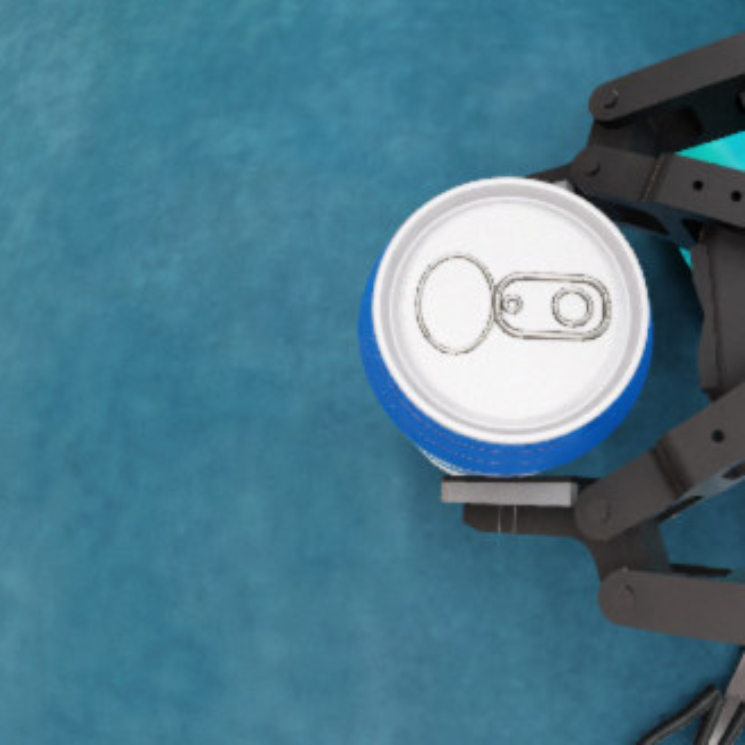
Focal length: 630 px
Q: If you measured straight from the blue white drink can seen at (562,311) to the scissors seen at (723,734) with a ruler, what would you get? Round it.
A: Approximately 8 inches.
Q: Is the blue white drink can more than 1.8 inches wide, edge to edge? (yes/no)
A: Yes.
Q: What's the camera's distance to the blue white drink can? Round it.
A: Approximately 5 inches.
